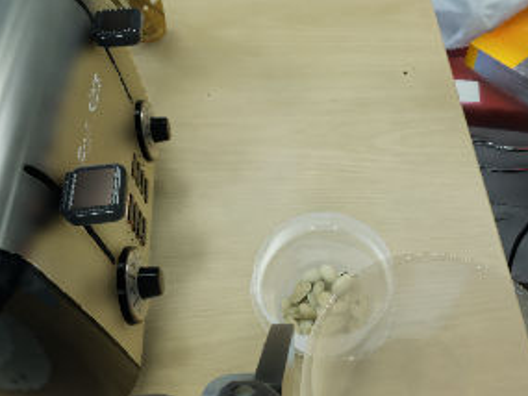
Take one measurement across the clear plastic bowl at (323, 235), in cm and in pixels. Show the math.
Real span: about 8.6 cm
Opposite edges: (250, 293), (362, 223)
Apparent span = sqrt((362 - 250)^2 + (293 - 223)^2) = 132 px
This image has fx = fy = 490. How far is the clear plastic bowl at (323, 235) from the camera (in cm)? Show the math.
Distance from the camera = focal length * real span / apparent span = 490 * 8.6 / 132 = 31.9 cm
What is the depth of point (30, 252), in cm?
21.2
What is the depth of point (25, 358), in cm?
22.3
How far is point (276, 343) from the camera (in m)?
0.137
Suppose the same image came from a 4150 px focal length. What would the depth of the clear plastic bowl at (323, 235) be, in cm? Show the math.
Distance from the camera = focal length * real span / apparent span = 4150 * 8.6 / 132 = 270.4 cm
